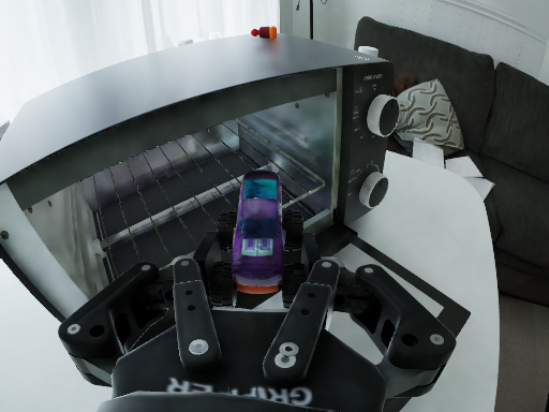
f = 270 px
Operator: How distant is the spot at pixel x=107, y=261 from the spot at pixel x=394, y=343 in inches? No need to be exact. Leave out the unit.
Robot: 12
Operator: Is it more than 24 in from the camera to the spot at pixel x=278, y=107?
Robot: No.
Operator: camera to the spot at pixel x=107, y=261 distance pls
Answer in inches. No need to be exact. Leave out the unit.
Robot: 11
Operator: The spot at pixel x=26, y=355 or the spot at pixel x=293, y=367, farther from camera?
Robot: spot at pixel x=26, y=355
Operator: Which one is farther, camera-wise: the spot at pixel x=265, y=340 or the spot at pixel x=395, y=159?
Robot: spot at pixel x=395, y=159
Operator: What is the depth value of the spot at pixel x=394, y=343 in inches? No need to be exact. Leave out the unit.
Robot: 3
